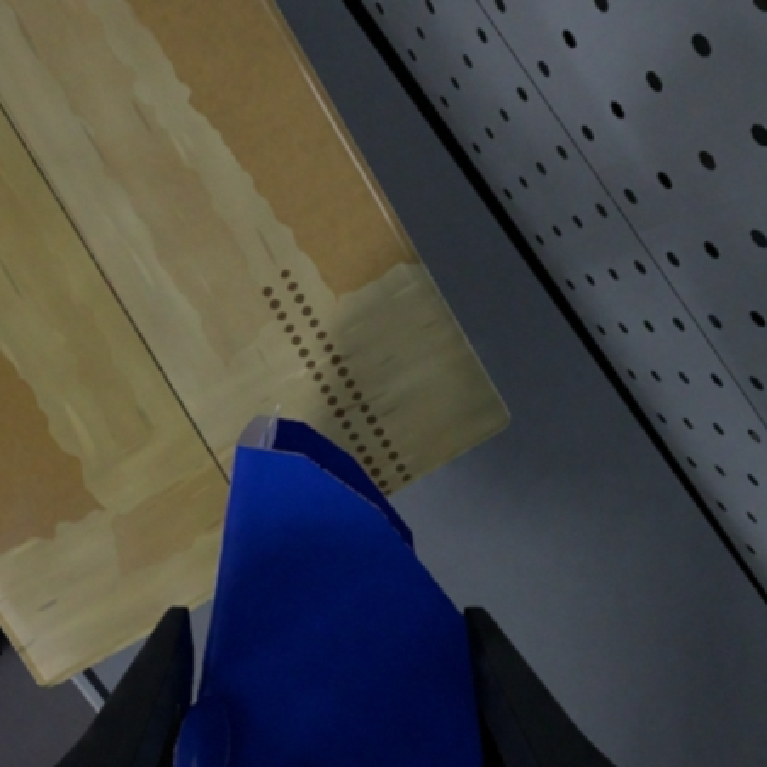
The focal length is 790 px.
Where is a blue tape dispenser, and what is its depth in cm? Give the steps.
Pixel: (323, 570)
Edges: (211, 610), (459, 610)
Apparent size = 459 - 211 = 248 px
Physical size ≈ 3.6 cm
Depth = focal length · physical size / apparent size = 790 · 3.6 / 248 = 11.5 cm
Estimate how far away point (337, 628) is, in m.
0.116
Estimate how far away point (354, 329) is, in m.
0.207
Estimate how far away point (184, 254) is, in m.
0.206
